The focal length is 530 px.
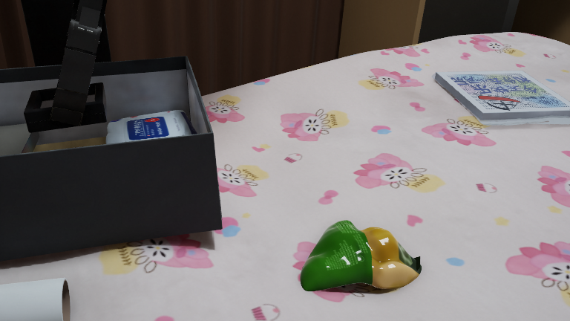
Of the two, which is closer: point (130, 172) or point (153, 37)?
point (130, 172)

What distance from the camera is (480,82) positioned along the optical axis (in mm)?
899

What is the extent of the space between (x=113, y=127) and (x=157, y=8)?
53.21 inches

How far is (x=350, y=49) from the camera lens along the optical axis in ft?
7.10

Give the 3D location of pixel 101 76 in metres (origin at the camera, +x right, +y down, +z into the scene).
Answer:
(-0.231, -0.105, 0.668)

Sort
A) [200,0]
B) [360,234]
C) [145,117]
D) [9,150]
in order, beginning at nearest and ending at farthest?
[360,234] < [9,150] < [145,117] < [200,0]

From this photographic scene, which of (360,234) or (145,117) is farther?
(145,117)

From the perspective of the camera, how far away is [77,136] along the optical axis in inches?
27.40

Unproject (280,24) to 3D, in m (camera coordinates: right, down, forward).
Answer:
(-0.017, -0.553, 2.169)

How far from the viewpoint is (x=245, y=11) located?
6.787 ft

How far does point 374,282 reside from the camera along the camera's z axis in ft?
1.64

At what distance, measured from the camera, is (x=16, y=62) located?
1743 millimetres

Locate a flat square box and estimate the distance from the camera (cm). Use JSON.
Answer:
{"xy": [487, 93], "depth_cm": 85.8}

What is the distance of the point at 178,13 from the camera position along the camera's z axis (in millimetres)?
1934

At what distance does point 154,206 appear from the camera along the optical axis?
502 millimetres

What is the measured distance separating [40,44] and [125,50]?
0.83m

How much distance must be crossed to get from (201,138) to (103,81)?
0.841 feet

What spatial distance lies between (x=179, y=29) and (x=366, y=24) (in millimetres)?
708
